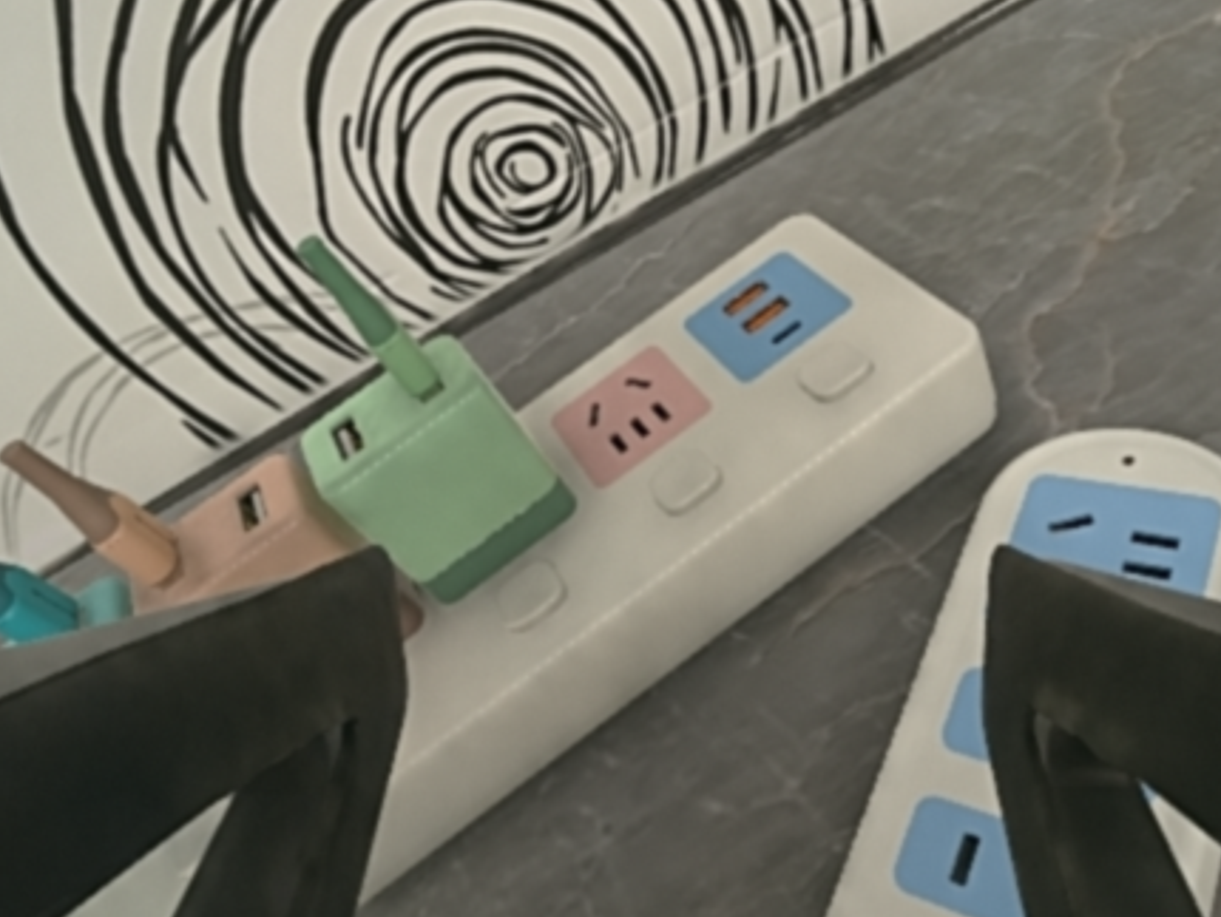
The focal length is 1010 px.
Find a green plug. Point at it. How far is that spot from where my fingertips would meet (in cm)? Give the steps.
Where the fingertips would meet: at (690, 640), depth ≈ 8.3 cm
Green plug: at (492, 484), depth ≈ 21.6 cm
Ahead = object depth - fingertip depth = 21.6 - 8.3 = 13.3 cm
Right of the fingertips ≈ -4.4 cm
Down from the fingertips ≈ -0.9 cm
Distance = sqrt(ahead^2 + right^2 + down^2) = sqrt(13.3^2 + (-4.4)^2 + (-0.9)^2) = 14.0 cm
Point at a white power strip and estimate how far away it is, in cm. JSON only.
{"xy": [793, 415], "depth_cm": 22.6}
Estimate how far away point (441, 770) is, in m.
0.212
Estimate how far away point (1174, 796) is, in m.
0.051
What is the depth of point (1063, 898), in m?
0.065
